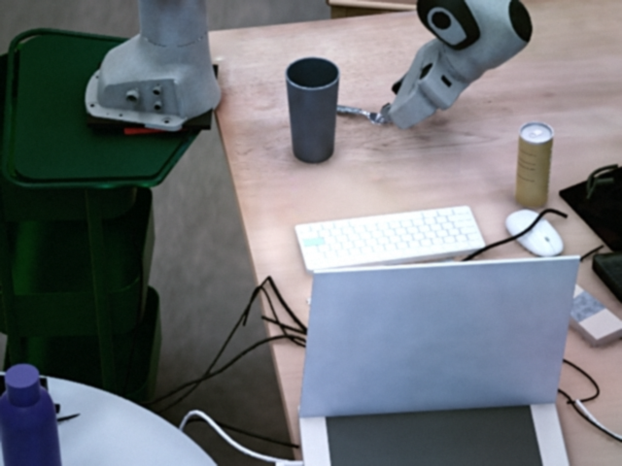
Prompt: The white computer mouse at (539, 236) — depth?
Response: 3.37 meters

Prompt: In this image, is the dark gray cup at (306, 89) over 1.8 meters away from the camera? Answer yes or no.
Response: Yes

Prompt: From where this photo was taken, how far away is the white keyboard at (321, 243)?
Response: 3.37 meters

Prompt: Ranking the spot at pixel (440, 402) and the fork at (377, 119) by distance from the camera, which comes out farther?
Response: The fork at (377, 119)

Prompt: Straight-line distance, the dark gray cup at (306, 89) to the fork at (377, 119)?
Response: 0.23 meters

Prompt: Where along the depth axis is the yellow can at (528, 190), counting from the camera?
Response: 3.42 meters

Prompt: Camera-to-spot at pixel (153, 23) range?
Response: 3.51 meters

